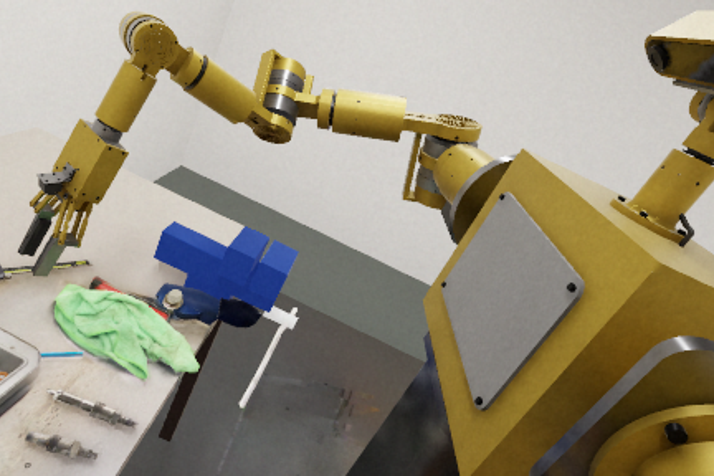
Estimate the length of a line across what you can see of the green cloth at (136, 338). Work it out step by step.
Real size ≈ 26.7 cm
Edges: (56, 297), (198, 370)
Size in the image = √((198 − 56)² + (370 − 297)²) = 160 px
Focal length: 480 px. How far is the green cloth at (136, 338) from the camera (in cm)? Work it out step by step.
Distance = focal length × real size ÷ size in the image = 480 × 26.7 ÷ 160 = 80.1 cm
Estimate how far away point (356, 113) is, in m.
0.850
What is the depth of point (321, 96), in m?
0.860
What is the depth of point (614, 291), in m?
0.348
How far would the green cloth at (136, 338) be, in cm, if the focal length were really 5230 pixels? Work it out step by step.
Distance = focal length × real size ÷ size in the image = 5230 × 26.7 ÷ 160 = 872.8 cm
